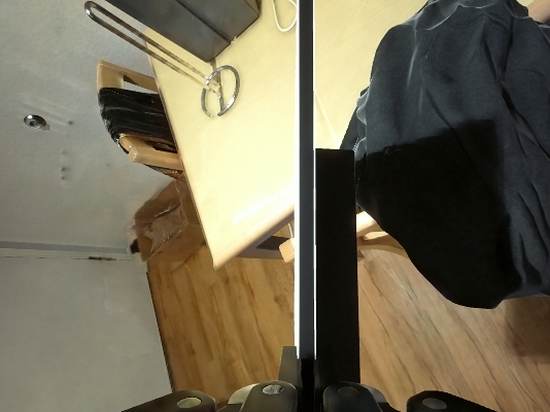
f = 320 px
how far forward along the approach axis is the black jacket at (473, 86) relative to the finger tips
Options: 25.4 centimeters | 15.5 centimeters
Answer: 15.5 centimeters
Work out how far left or right the black jacket at (473, 86) is from the claw.
Options: 15.4 centimeters to the right | 15.4 centimeters to the left
Answer: 15.4 centimeters to the right
To point directly at the black jacket at (473, 86), which way does the arm need to shift in the wrist camera view, upward or downward?
Options: down | up
Answer: up
